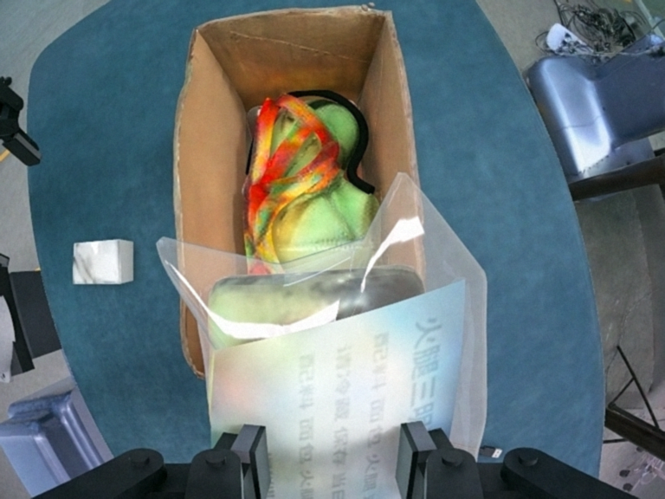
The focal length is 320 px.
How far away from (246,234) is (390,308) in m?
0.185

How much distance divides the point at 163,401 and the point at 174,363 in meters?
0.058

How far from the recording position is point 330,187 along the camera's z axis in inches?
9.98

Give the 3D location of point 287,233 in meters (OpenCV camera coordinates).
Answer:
(-0.035, -0.012, 0.246)

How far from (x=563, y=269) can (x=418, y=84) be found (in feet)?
0.930

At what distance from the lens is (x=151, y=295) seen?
1.061 ft

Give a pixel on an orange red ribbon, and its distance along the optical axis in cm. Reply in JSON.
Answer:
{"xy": [258, 197], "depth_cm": 24.5}

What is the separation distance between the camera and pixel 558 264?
12.82 inches

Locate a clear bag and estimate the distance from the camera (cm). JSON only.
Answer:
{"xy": [271, 348], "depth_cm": 8.4}

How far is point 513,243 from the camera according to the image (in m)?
0.326

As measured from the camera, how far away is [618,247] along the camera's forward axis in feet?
3.544

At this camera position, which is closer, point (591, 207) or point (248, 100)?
point (248, 100)

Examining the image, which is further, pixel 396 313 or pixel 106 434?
pixel 106 434

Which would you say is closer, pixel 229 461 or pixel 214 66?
pixel 229 461

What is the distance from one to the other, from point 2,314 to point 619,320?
6.663ft

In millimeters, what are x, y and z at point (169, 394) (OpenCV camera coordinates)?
(-194, 173, 322)

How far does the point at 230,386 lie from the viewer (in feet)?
0.275

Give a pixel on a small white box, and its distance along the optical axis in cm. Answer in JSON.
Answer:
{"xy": [98, 254], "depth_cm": 29.7}

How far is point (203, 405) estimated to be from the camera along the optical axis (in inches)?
12.69

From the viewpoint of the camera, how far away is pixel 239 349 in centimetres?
8.5
